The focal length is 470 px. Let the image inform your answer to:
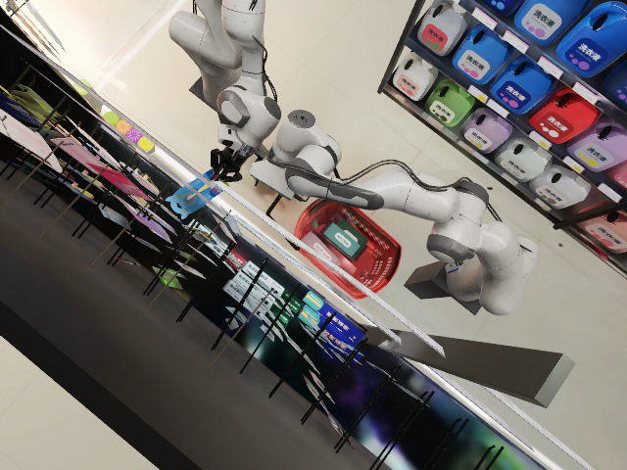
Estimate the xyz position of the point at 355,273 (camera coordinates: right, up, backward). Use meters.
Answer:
(0.211, -0.196, -2.383)

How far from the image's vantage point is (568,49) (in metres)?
1.586

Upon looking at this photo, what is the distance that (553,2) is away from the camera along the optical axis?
4.876 feet

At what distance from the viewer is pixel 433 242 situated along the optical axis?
116.5 centimetres

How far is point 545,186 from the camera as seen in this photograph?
2316 mm

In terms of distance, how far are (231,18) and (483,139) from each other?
5.127ft

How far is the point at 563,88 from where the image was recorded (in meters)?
1.804

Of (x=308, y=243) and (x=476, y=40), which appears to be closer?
(x=476, y=40)

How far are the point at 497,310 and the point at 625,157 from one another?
97.7cm

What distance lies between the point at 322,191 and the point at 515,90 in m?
1.199

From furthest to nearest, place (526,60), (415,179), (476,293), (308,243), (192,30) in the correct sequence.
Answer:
(308,243), (526,60), (476,293), (192,30), (415,179)

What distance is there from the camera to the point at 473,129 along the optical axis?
91.44 inches

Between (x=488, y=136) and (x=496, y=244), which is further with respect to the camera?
(x=488, y=136)

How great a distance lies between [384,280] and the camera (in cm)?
205.2

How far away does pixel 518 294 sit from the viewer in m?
1.336

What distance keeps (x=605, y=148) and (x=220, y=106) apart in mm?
1500

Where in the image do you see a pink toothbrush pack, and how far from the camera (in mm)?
(119, 182), 981 mm

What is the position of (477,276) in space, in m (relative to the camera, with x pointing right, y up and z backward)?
(0.526, -0.133, -1.506)
